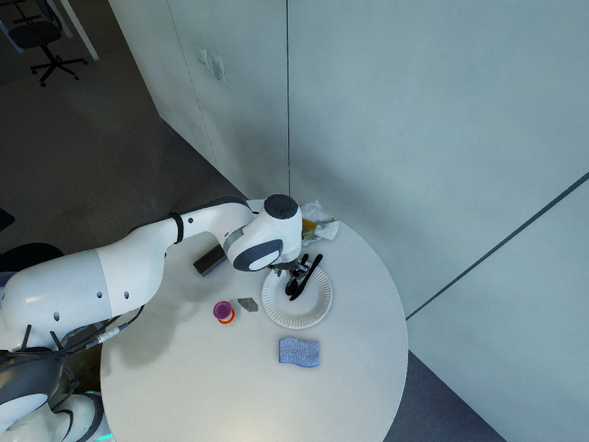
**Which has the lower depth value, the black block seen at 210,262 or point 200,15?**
black block seen at 210,262

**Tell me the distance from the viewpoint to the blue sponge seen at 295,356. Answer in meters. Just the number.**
0.805

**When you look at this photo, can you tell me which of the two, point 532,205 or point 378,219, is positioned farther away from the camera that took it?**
point 378,219

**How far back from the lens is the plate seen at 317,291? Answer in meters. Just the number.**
0.929

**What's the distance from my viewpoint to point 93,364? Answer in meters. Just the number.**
0.975

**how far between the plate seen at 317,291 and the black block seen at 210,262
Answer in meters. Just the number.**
0.366

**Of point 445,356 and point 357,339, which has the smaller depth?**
point 357,339

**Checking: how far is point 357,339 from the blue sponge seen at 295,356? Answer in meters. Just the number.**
0.193

